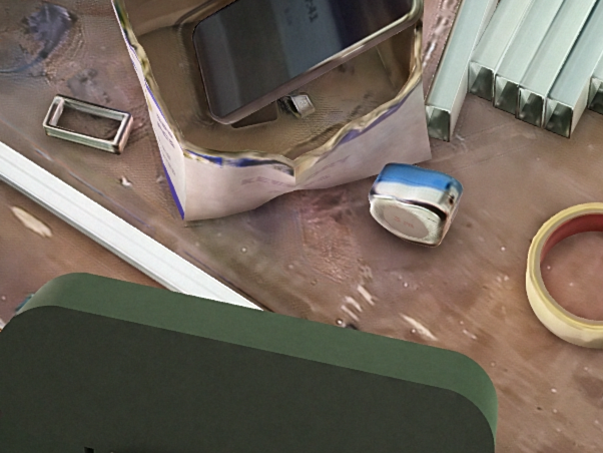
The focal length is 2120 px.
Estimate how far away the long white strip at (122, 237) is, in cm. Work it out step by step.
Physical size: about 2.1 cm
Edge pixels: (113, 252), (130, 225)
Size in the image = sqrt((130 - 113)^2 + (252 - 225)^2) = 32 px
Depth = focal length * physical size / size in the image = 2120 * 2.1 / 32 = 139.1 cm
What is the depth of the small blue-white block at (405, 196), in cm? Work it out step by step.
Physical size: about 5.6 cm
Edge pixels: (374, 181), (452, 220)
Size in the image = sqrt((452 - 374)^2 + (220 - 181)^2) = 87 px
Depth = focal length * physical size / size in the image = 2120 * 5.6 / 87 = 136.5 cm
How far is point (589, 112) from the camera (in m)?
1.430
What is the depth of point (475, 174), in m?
1.408
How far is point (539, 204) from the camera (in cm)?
139.7
